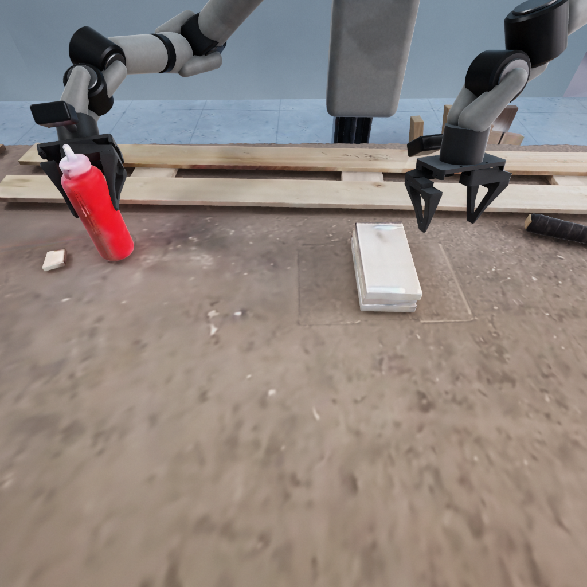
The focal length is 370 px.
I'd like the distance from the camera to the spot at pixel (438, 580). Round it. Answer: It's about 34cm away.
From where this photo was taken, how far away is the spot at pixel (72, 464)? Round it. Answer: Estimated at 41cm.
Tell me the distance from the camera to the white block @ (53, 260). Round it. Answer: Depth: 60cm.
Does the flat rectangular block @ (403, 306) sit beyond the 30cm mark from the camera? Reply YES or NO. Answer: YES
Which of the red squeeze bottle @ (102, 223) or the light pine board @ (132, 186) is the shorter distance from the camera? Answer: The red squeeze bottle, it seems.
camera to the spot at pixel (214, 576) distance pls
Round it. Answer: 34cm, roughly.
Which of the spot at pixel (533, 529) and the spot at pixel (112, 402) is the camera farther from? Answer: Farther: the spot at pixel (112, 402)
